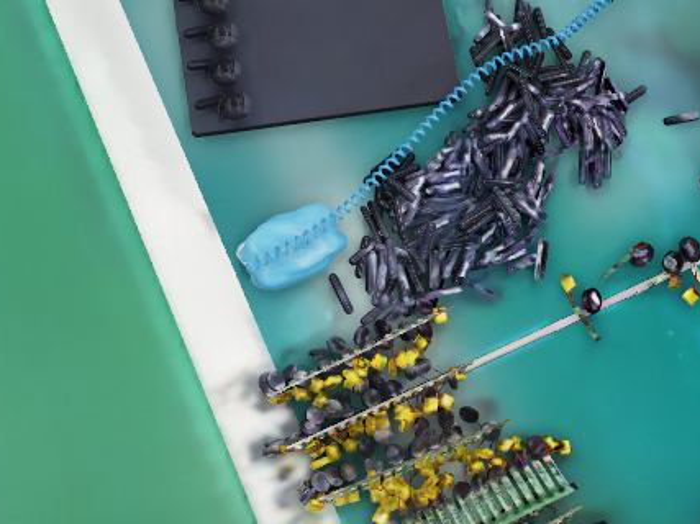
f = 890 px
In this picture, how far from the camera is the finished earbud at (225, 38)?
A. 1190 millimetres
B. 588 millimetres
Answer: B. 588 millimetres
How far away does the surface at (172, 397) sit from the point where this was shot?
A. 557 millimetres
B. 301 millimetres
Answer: A. 557 millimetres
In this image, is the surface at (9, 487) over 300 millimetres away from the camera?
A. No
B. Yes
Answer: B. Yes
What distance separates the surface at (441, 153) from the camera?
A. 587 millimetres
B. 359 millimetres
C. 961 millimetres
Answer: A. 587 millimetres
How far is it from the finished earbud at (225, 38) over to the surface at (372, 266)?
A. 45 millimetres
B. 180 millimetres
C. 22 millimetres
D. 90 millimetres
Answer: B. 180 millimetres
